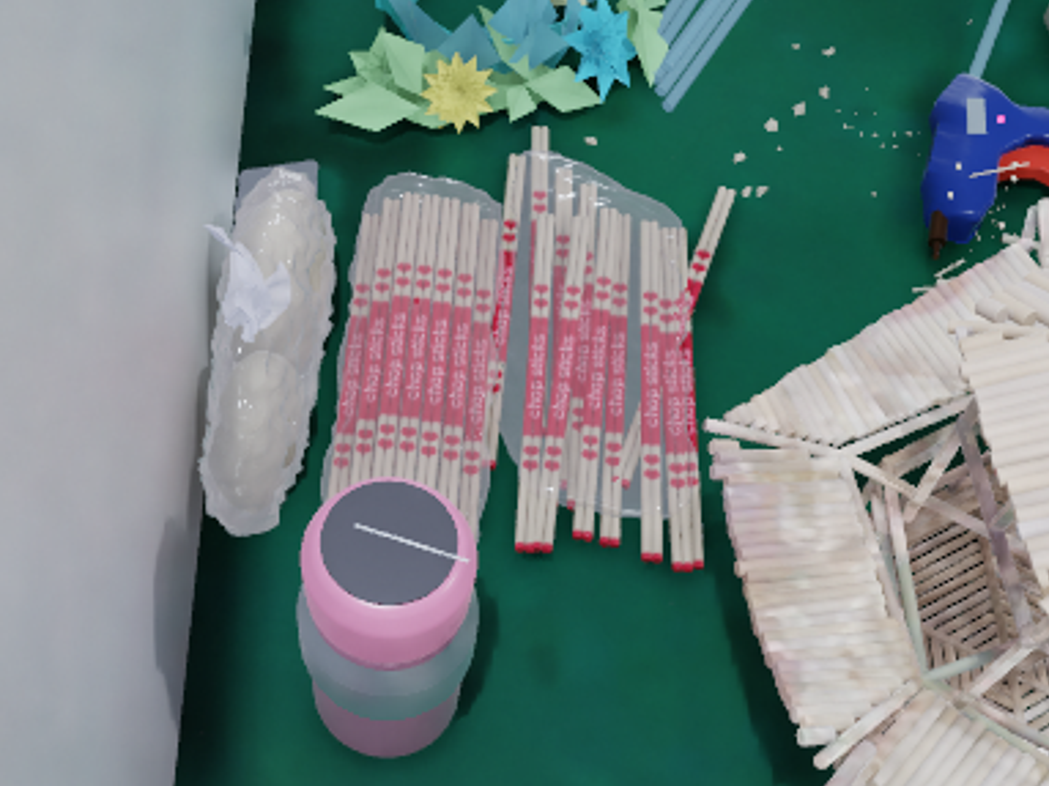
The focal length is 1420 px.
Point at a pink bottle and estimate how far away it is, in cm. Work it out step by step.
Position in the image: (379, 568)
Edges: (296, 617), (478, 617)
Size in the image = 478 − 296 = 182 px
Real size ≈ 7.0 cm
Distance = focal length × real size ÷ size in the image = 1420 × 7.0 ÷ 182 = 54.6 cm
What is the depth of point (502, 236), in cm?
74.4
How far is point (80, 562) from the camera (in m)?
0.419
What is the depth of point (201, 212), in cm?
64.4
